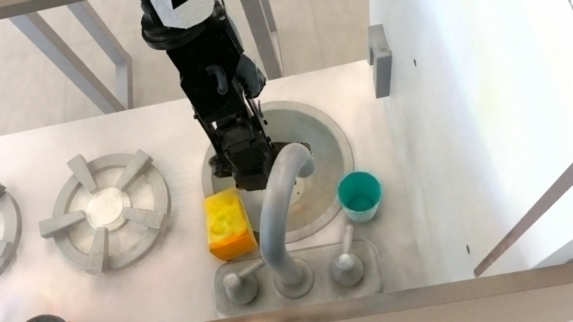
Tell me how wide the teal cup located at [359, 185] is. [cm] Leave out the unit.
Answer: 4.0
Please give distance of the spout located at [285, 265] from the teal cup located at [359, 185]. [cm] Leave out the unit.
Answer: 13.9
Give me the range from the camera to the teal cup located at [359, 185]. [cm] Leave out the unit.
Answer: 50.8
